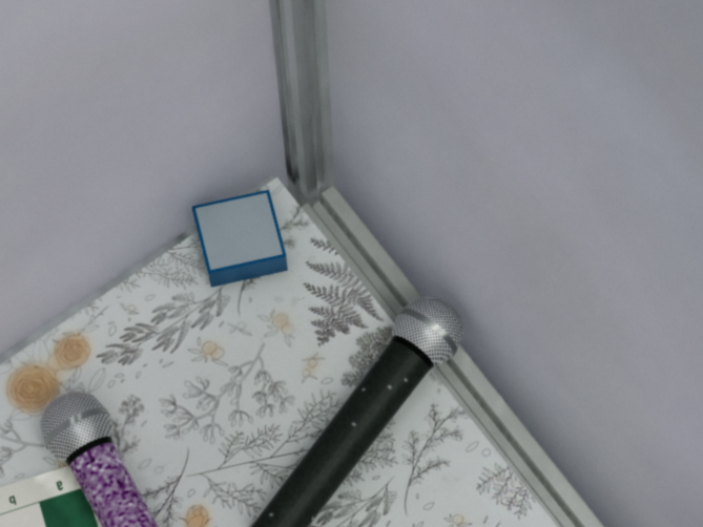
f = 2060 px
Input: Kindly provide the distance between the black microphone near x=414, y=341 and the blue grey block near x=236, y=254.
(a) 0.15 meters
(b) 0.07 meters
(c) 0.05 meters
(d) 0.11 meters
Output: (a)
Input: Where along the depth axis is the surface at x=318, y=477, counting from the camera?
(a) 1.51 meters
(b) 6.07 meters
(c) 3.03 meters
(d) 0.75 meters
Output: (a)
Input: Estimate depth: the surface at x=353, y=260.
(a) 2.67 meters
(b) 1.64 meters
Output: (b)
